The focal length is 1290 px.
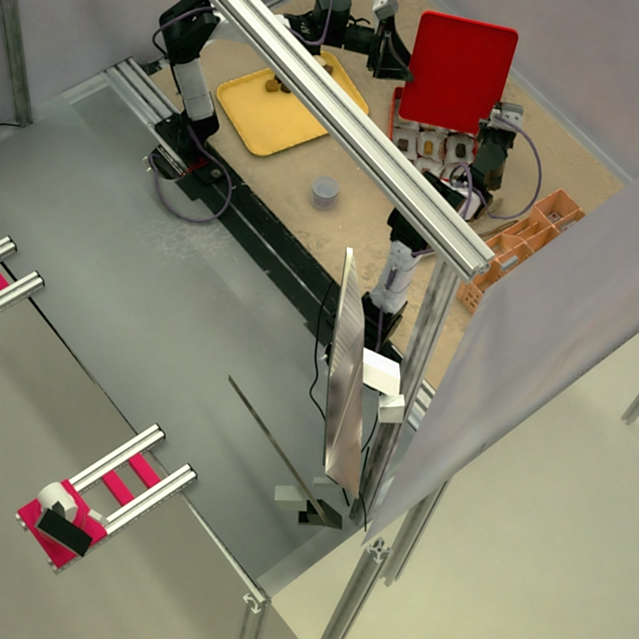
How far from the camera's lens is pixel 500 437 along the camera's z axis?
2649 mm

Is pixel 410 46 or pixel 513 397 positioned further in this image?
pixel 410 46

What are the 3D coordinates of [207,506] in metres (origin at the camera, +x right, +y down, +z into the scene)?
(-0.212, 0.356, 2.444)

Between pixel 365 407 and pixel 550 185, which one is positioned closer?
pixel 365 407

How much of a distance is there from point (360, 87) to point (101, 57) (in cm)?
59.8

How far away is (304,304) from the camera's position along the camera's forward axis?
2690 mm

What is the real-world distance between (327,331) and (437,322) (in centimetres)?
88.3

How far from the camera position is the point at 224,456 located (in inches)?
98.40

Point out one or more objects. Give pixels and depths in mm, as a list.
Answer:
- white paper cup [439,142]: 2946 mm
- red box lid [454,92]: 2687 mm

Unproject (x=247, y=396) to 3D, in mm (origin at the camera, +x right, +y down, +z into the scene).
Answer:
(-144, 154, 2569)

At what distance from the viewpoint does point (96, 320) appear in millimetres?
2620

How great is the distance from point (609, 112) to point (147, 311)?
3.736ft

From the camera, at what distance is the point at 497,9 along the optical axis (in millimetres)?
3040

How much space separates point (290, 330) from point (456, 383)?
26.36 inches

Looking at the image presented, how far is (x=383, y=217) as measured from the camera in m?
2.830

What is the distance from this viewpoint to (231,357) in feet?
8.564

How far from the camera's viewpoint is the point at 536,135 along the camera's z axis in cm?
299.0

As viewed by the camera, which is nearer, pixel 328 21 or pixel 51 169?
pixel 328 21
